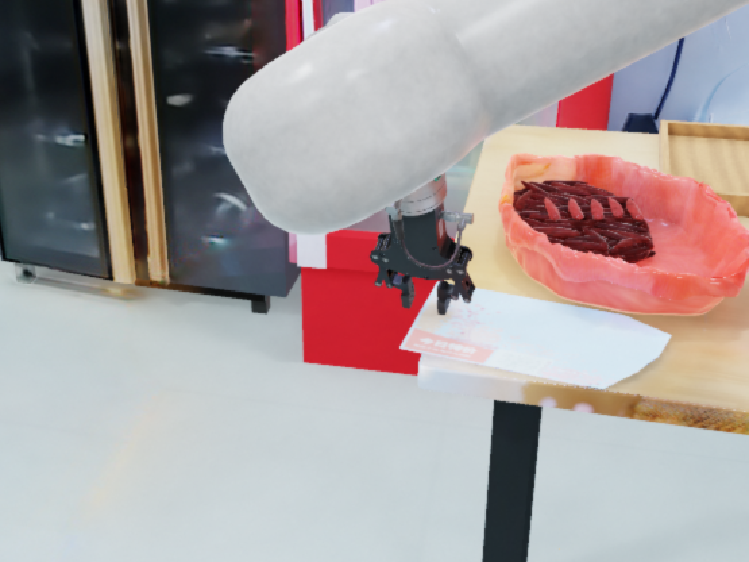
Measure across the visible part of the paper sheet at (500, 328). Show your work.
Actual size ≈ 21.3 cm
Edge pixels: (419, 312), (652, 360)
Size in pixels = √((652 - 419)² + (360 - 312)²) = 238 px
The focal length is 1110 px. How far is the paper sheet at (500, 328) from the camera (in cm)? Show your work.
Depth = focal length · actual size / size in pixels = 1110 · 21.3 / 238 = 99.3 cm
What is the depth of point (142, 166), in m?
2.367
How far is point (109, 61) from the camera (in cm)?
229.3
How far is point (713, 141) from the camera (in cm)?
138.0
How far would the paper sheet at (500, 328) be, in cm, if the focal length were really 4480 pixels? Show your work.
Depth = focal length · actual size / size in pixels = 4480 · 21.3 / 238 = 400.9 cm
